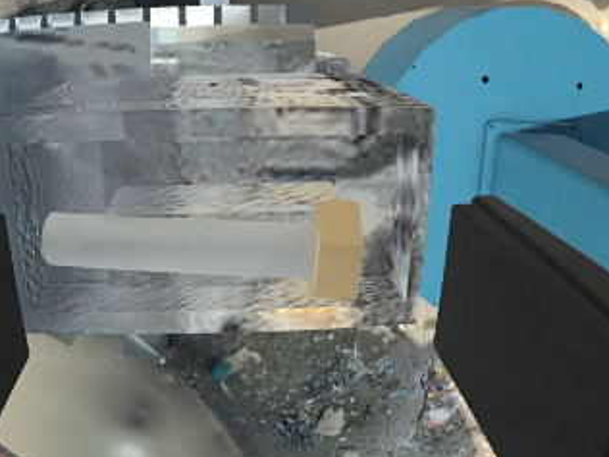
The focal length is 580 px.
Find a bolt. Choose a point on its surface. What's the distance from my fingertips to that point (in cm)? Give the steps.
Where the fingertips would meet: at (230, 286), depth ≈ 7.6 cm
Bolt: at (245, 255), depth ≈ 8.1 cm
Ahead = object depth − fingertip depth = 8.1 − 7.6 = 0.5 cm
Right of the fingertips ≈ 0.2 cm
Down from the fingertips ≈ -0.4 cm
Distance = √(ahead² + right² + down²) = √(0.5² + 0.2² + (-0.4)²) = 0.7 cm
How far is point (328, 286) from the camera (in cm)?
7.9
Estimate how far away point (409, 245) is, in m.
0.094
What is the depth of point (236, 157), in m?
0.099
